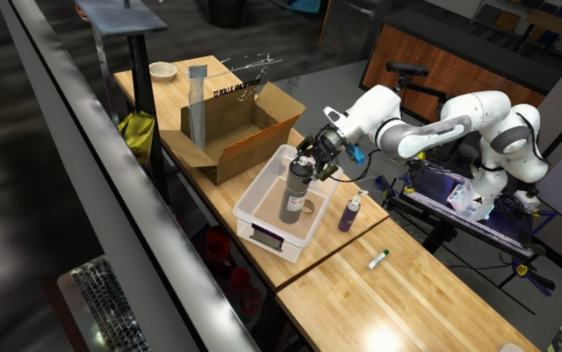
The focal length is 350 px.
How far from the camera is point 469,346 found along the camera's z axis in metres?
1.086

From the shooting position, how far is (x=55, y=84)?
1.698 feet

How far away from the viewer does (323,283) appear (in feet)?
3.811

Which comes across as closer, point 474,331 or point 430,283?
point 474,331

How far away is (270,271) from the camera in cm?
116.5

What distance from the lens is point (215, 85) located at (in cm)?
191.3

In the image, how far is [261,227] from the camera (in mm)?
1124

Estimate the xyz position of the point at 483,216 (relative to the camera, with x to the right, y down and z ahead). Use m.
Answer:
(0.882, 0.174, 1.516)

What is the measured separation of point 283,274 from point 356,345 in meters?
0.309

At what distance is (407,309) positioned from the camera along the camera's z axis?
1142 millimetres

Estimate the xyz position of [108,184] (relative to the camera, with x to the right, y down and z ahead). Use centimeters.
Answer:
(-20.1, 1.0, 40.5)

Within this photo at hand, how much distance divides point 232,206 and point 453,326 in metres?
0.857

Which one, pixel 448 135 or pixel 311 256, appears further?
pixel 311 256

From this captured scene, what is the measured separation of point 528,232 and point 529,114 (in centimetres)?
72.5

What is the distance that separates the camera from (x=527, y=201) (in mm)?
1621

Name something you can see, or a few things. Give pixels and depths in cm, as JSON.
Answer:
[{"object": "translucent strip", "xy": [198, 91], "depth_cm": 120.9}, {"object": "grey water bottle", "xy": [285, 216], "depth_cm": 110.8}, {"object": "bowl", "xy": [156, 71], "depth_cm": 190.5}, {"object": "purple pump bottle", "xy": [346, 224], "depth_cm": 129.1}]

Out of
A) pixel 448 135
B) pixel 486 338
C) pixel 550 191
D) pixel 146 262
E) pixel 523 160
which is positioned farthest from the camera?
pixel 550 191

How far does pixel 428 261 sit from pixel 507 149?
19.19 inches
